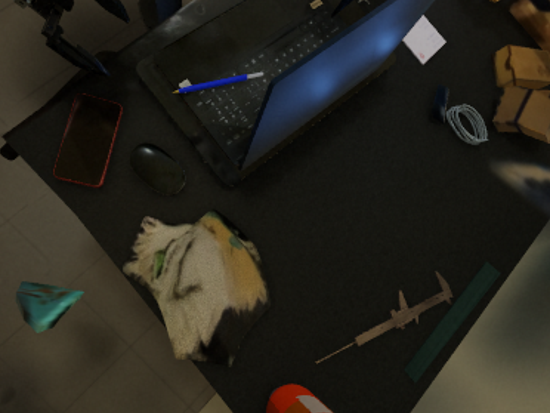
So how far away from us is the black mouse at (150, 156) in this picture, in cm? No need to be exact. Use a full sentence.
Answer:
In this image, the depth of the black mouse at (150, 156) is roughly 47 cm.
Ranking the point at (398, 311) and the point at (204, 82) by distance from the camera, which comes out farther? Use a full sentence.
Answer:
For the point at (398, 311) versus the point at (204, 82), the deeper object is the point at (398, 311).
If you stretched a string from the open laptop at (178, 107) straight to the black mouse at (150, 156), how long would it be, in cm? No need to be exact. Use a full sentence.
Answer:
The open laptop at (178, 107) and the black mouse at (150, 156) sit about 10 cm from each other.
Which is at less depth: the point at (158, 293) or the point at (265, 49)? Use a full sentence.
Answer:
Between the point at (158, 293) and the point at (265, 49), the one closer to the camera is the point at (158, 293).
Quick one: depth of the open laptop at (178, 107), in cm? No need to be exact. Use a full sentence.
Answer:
By my estimate, the open laptop at (178, 107) is 51 cm from the camera.
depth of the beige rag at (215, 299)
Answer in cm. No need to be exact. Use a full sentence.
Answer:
Along the camera's viewing axis, the beige rag at (215, 299) is 47 cm out.
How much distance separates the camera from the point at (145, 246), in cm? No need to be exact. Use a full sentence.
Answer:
From the lens, the point at (145, 246) is about 46 cm away.
